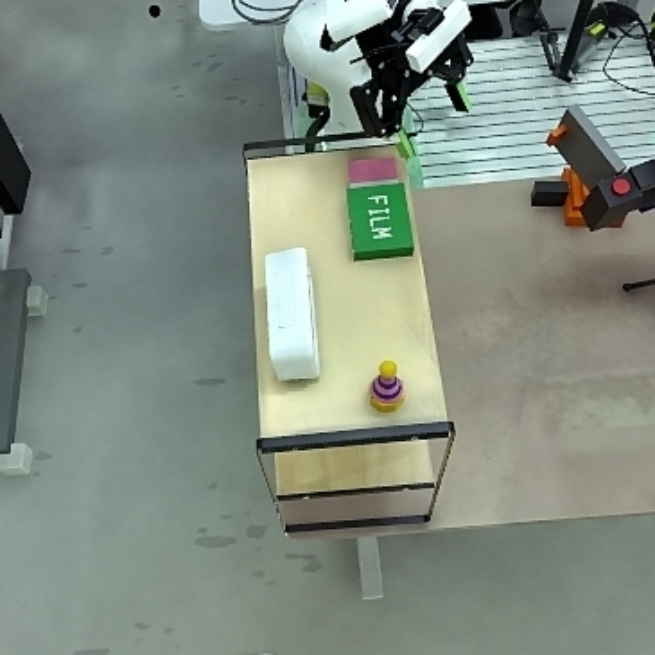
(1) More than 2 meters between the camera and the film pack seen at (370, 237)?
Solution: no
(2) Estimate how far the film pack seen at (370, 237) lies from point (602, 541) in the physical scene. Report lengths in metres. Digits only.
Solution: 1.35
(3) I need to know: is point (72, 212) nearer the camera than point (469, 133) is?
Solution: no
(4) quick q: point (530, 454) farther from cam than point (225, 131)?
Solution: no
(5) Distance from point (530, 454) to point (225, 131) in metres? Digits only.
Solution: 1.80
